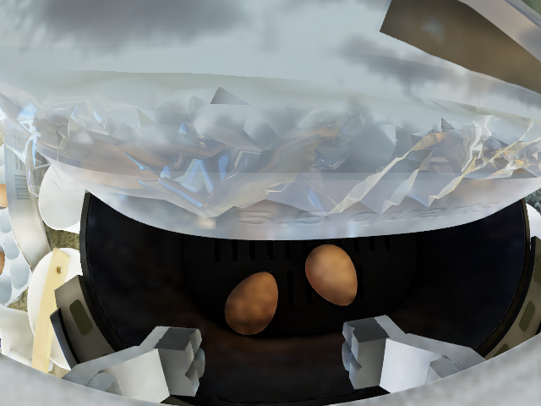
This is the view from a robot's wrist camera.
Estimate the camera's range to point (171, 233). 0.208m
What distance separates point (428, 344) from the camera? 0.055m
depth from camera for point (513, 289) 0.094m
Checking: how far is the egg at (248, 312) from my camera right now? 0.174m
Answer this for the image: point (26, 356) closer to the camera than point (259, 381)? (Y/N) N
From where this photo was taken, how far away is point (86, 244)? 0.104m
